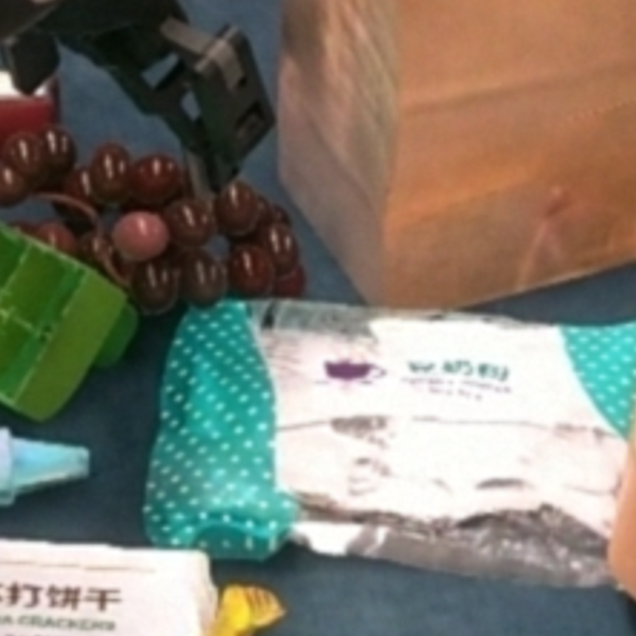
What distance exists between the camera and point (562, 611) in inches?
88.67

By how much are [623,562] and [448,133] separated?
0.214 meters

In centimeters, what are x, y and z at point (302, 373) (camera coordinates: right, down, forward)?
(-0.6, 2.2, 230.9)

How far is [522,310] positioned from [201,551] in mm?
213

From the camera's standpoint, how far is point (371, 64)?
2.347 m

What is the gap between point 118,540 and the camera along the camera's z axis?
2.283 metres

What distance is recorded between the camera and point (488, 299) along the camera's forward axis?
2.411 metres

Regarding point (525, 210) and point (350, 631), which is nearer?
point (350, 631)

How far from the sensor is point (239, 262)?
237.2 cm

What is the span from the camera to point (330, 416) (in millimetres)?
2283

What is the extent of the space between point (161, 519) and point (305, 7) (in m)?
0.256

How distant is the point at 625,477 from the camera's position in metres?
2.241

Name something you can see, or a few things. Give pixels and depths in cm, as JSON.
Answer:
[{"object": "green holder", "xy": [10, 316], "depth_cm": 233.5}, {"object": "dark red grapes", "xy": [150, 201], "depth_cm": 238.1}]

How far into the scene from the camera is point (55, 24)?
2200 mm

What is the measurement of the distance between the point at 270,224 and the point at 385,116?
8.4 cm

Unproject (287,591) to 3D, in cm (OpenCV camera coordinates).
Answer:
(-1.2, 10.6, 225.9)
